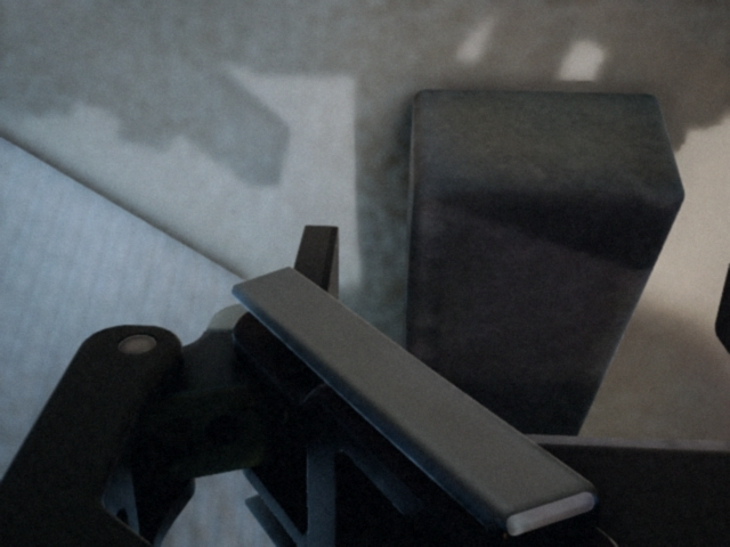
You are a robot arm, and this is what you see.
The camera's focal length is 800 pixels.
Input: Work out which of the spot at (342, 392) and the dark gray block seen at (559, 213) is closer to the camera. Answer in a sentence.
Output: When the spot at (342, 392) and the dark gray block seen at (559, 213) are compared by distance to the camera, the closer is the spot at (342, 392).
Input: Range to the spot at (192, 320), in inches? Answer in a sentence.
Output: The distance between the lens and the spot at (192, 320) is 7.6 inches.
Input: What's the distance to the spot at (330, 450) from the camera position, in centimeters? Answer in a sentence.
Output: The z-distance from the camera to the spot at (330, 450) is 9.5 centimeters.
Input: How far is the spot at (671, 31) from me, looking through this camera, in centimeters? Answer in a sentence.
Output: The range from the camera to the spot at (671, 31) is 15.1 centimeters.
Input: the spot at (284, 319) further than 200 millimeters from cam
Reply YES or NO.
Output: NO
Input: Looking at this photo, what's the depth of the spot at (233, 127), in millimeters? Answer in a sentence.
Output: From where the picture was taken, the spot at (233, 127) is about 173 millimeters away.
